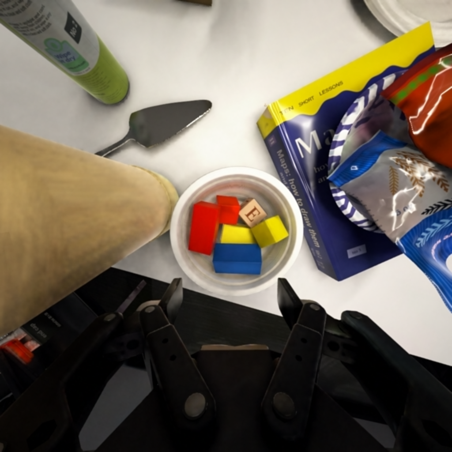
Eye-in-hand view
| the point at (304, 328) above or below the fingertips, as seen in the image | below |
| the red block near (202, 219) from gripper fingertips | 7.8cm |
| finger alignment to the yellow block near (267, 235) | 4.4cm right, 3.0cm up |
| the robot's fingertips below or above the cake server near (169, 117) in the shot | below |
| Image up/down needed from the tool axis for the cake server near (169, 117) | up |
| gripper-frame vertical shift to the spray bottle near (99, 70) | 20.0cm up |
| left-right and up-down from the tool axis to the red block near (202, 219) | 3.0cm left, 4.9cm up |
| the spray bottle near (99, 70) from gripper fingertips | 24.7cm |
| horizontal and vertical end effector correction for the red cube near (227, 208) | 0.2cm left, 6.0cm up |
